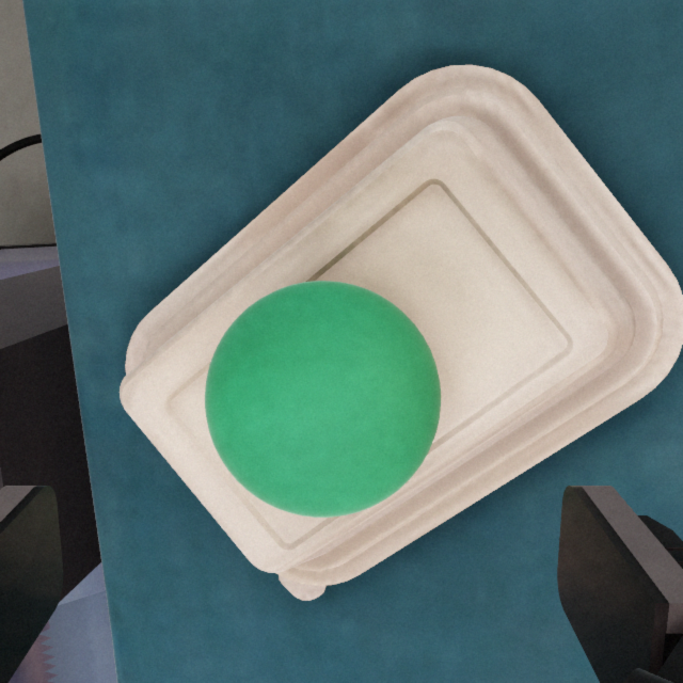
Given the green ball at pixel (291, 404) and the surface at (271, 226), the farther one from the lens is the surface at (271, 226).
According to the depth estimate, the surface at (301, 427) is 6.6 in from the camera.
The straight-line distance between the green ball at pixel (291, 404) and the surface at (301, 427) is 0.2 in.
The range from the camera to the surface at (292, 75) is 10.4 in.
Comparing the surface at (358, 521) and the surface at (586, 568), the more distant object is the surface at (358, 521).
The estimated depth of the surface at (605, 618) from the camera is 4.1 in.
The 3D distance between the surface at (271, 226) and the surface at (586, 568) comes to 6.6 in.
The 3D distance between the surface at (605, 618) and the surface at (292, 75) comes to 8.5 in.
